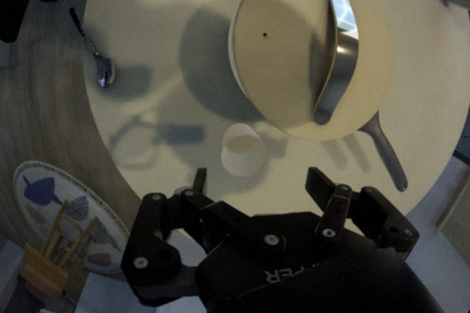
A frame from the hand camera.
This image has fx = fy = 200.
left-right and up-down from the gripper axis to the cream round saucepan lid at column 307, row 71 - Right by 5 cm, up by 9 cm.
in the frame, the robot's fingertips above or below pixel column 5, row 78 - Below.
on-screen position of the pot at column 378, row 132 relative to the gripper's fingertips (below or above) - Above.
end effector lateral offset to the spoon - Left by 21 cm.
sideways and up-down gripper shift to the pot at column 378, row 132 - Right by 18 cm, up by 2 cm.
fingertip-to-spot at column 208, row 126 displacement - Left by 5 cm, up by 0 cm, forward by 17 cm.
